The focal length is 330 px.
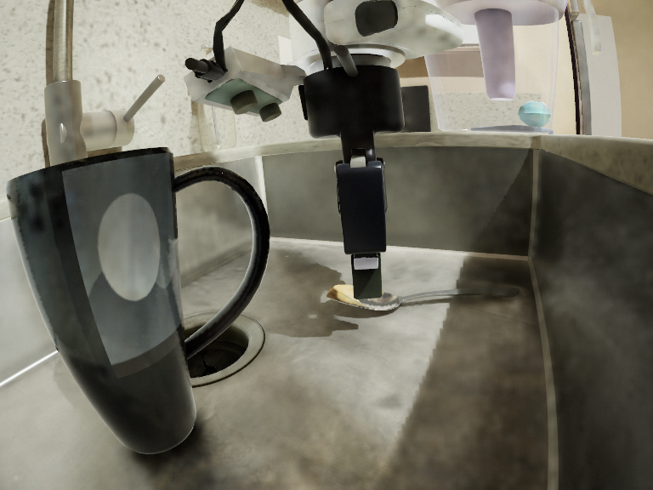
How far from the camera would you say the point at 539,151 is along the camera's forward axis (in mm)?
308

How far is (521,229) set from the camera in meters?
0.35

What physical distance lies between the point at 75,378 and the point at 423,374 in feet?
0.68

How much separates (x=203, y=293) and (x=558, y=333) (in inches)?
13.55

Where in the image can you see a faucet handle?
(121, 140)

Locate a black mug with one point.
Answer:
[114,333]

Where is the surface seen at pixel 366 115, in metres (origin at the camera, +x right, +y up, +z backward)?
(0.026, 0.086, -0.210)

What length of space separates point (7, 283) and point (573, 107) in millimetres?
1006

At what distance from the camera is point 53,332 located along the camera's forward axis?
113 millimetres

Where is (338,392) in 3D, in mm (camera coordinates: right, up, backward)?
(8, -95, -201)

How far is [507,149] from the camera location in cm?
33.3

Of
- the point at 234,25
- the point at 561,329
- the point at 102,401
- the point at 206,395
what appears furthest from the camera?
the point at 234,25

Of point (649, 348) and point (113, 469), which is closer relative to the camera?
point (649, 348)

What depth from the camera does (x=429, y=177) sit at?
387mm

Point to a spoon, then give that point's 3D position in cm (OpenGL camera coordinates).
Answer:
(338,291), at (1.1, -4.2, -30.0)

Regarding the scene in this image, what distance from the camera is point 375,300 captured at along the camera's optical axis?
307 millimetres

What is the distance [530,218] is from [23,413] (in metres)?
0.53

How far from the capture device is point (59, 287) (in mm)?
105

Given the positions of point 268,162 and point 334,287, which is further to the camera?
point 268,162

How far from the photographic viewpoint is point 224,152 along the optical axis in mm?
439
